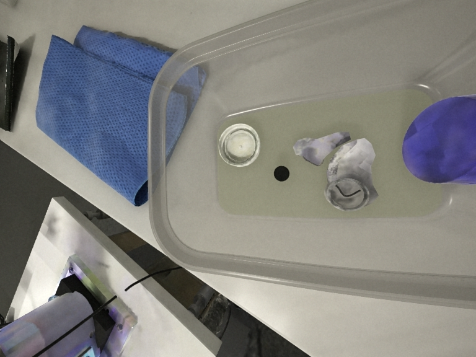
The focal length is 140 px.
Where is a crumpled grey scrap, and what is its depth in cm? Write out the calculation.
Location: (343, 170)
Edges: (347, 143), (352, 211)
Size in the image = sqrt((352 - 347)^2 + (211 - 143)^2) = 68 px
Actual size ≈ 4.0 cm
Depth = focal length * actual size / size in the image = 140 * 4.0 / 68 = 8.2 cm
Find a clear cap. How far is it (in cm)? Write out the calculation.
Location: (240, 143)
Edges: (239, 123), (239, 166)
Size in the image = 166 - 123 = 43 px
Actual size ≈ 3.2 cm
Depth = focal length * actual size / size in the image = 140 * 3.2 / 43 = 10.4 cm
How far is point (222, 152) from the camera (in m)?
0.114
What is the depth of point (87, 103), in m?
0.160
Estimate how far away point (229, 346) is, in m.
1.024
